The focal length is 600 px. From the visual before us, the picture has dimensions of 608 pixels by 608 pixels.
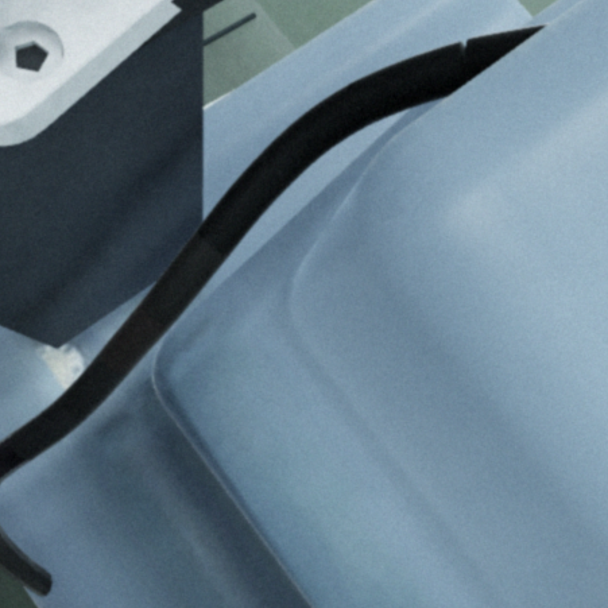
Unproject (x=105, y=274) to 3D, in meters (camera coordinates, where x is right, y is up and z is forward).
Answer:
(-0.127, 0.019, 0.374)

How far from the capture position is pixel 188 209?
0.371 meters

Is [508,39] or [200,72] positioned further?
[200,72]

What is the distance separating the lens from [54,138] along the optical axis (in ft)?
0.655

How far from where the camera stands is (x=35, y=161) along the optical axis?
0.204 m

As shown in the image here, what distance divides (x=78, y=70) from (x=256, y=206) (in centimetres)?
8.7

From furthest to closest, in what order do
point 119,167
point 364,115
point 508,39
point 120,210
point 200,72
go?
point 120,210, point 119,167, point 200,72, point 364,115, point 508,39

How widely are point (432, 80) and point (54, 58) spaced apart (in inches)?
4.58

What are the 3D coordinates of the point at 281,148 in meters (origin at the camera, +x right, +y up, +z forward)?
(-0.008, 0.056, 0.211)

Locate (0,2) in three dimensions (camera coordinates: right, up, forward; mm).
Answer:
(-74, 74, 138)

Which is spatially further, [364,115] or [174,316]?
[174,316]

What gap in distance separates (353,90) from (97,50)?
91 mm

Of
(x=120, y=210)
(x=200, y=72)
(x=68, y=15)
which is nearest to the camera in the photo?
(x=68, y=15)

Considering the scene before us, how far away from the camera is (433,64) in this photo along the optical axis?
7.56 inches

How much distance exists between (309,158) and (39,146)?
0.094m

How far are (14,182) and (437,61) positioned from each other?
15.2 centimetres

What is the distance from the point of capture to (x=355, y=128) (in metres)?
0.209

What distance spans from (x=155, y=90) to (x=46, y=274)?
0.444ft

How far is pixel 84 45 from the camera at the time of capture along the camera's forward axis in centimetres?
14.2

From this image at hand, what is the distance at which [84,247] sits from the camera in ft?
1.012

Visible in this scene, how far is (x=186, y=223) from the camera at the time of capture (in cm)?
39.5

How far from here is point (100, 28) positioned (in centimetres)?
14.3

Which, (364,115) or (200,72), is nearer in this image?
(364,115)
